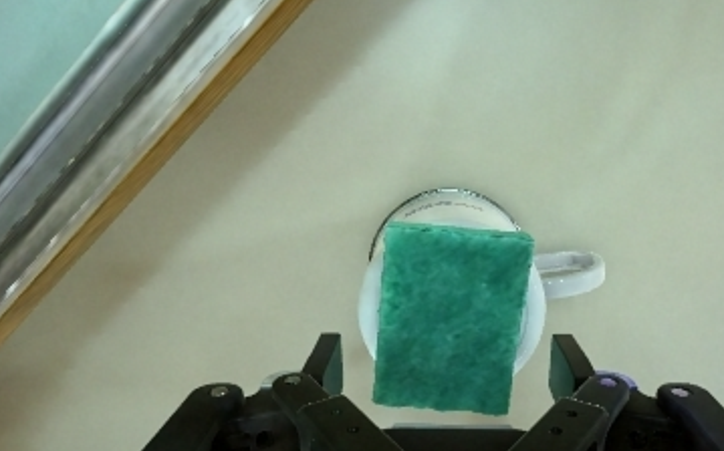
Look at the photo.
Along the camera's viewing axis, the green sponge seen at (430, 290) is 8.8 inches out.
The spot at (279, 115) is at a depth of 13.0 inches.
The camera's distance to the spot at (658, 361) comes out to 12.7 inches.
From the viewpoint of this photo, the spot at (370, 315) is 9.8 inches away.
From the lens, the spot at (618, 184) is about 12.1 inches away.
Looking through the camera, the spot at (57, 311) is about 14.6 inches away.
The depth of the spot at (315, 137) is 13.0 inches.
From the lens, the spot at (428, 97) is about 12.4 inches away.
